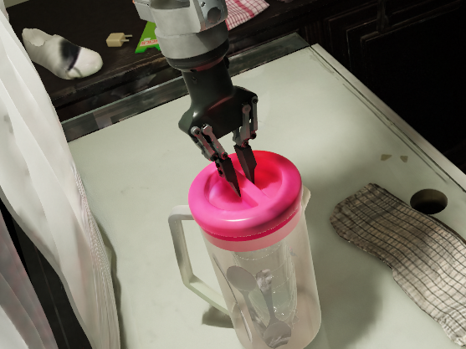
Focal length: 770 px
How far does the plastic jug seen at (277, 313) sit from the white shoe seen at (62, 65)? about 3 feet
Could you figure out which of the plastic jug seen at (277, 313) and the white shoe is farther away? the white shoe
